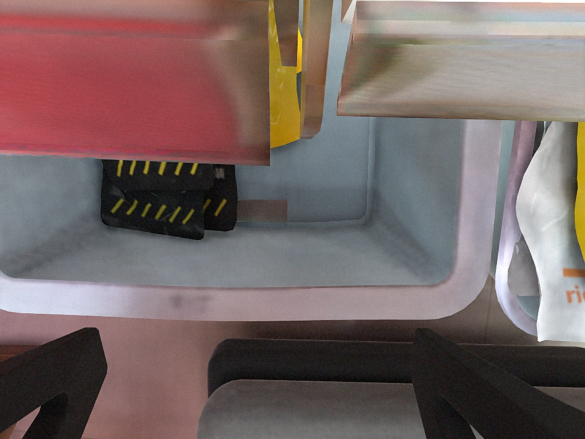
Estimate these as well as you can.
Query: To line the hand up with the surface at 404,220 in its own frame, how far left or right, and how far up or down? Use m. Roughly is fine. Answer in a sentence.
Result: Move the gripper 0.08 meters right and 0.02 meters down.
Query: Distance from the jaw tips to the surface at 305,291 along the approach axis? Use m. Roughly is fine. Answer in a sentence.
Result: It's 0.08 meters.
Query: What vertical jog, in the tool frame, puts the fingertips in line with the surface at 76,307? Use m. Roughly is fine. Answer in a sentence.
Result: For the arm to point straight at the surface at 76,307, its up/down shift in the gripper's frame is 0.05 meters down.
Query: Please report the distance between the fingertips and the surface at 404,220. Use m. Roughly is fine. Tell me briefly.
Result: 0.16 meters away.
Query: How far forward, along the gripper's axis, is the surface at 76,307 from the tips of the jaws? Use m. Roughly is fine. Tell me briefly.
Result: 0.08 meters from the fingertips.
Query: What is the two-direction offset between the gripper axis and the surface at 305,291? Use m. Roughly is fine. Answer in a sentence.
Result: The sideways and vertical offset from the gripper's axis to the surface at 305,291 is 0.02 meters right and 0.04 meters down.
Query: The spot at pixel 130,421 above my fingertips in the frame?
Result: No.
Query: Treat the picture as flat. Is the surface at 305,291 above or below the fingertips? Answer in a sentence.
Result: The surface at 305,291 appears above the fingertips in the picture.
